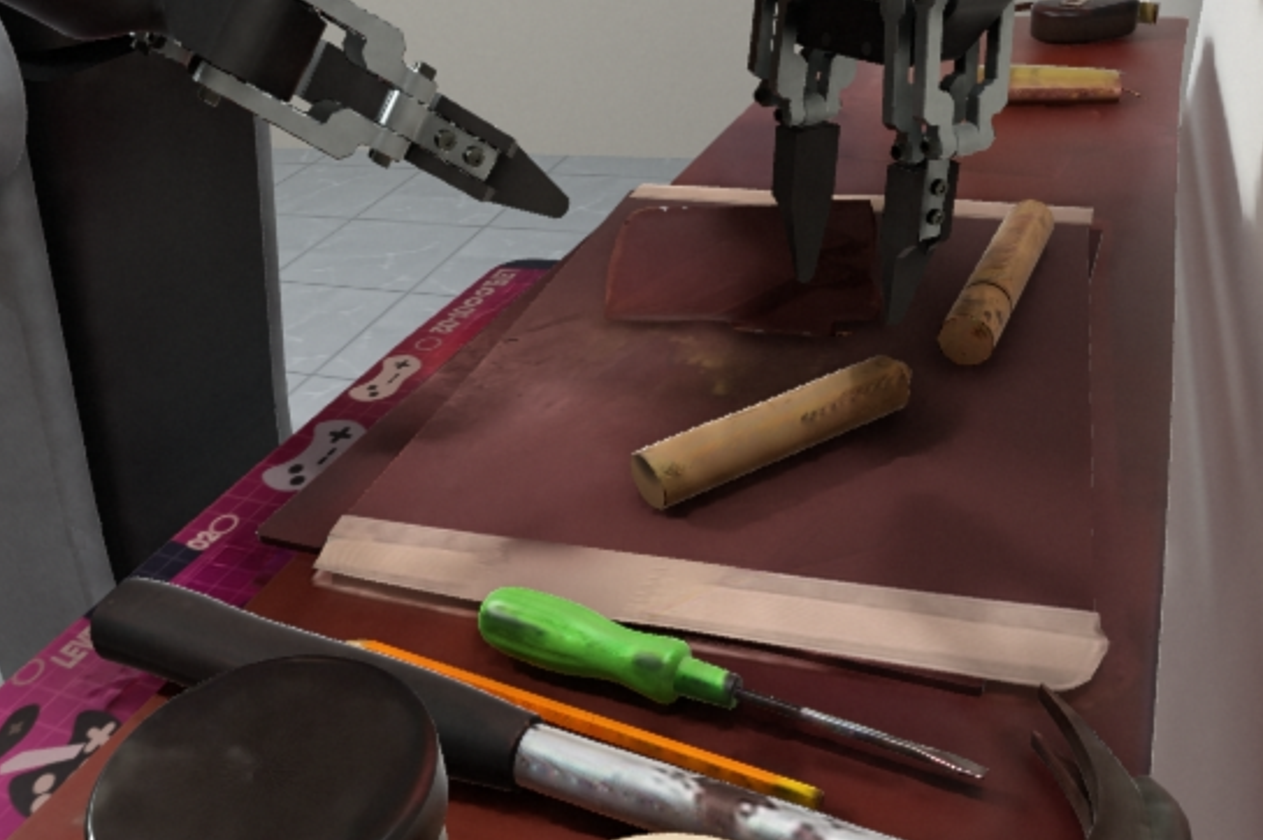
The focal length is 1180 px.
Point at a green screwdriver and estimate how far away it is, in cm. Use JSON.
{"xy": [672, 667], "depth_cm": 35.1}
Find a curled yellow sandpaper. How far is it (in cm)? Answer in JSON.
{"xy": [1020, 93], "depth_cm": 81.1}
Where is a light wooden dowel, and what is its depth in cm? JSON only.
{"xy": [1025, 240], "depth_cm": 55.6}
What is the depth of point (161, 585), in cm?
40.0
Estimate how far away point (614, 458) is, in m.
0.471
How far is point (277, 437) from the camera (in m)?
0.824
